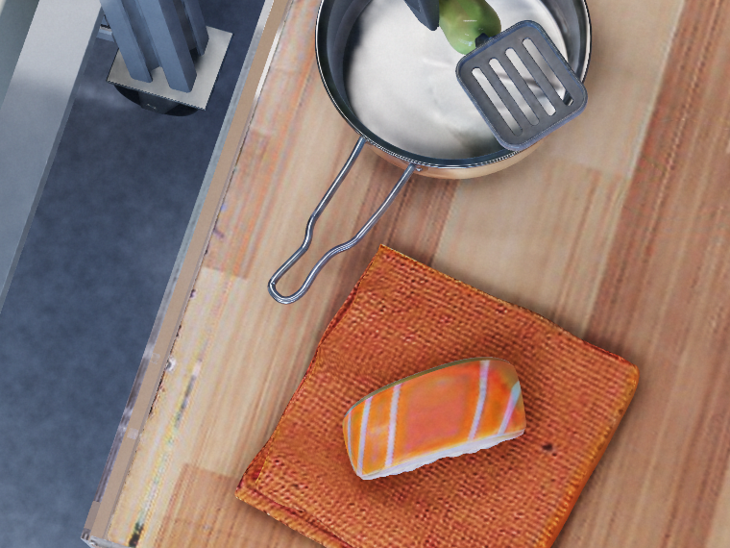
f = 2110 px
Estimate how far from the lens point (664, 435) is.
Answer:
Approximately 74 cm
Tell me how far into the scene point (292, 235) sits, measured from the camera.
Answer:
Approximately 77 cm
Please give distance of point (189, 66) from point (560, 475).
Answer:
Approximately 60 cm
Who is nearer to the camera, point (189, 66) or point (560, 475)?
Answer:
Point (560, 475)
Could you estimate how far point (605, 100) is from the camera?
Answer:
Approximately 78 cm
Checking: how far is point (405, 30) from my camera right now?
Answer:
Approximately 79 cm
